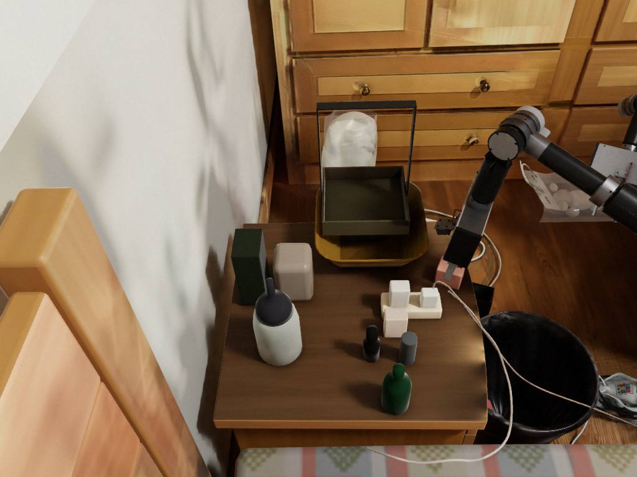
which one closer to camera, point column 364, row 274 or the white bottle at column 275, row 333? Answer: The white bottle at column 275, row 333.
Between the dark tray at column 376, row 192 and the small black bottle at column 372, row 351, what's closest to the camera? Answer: The small black bottle.
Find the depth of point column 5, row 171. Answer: 0.44 meters.
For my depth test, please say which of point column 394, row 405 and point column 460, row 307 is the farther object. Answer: Point column 460, row 307.
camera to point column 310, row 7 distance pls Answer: 1.55 meters.
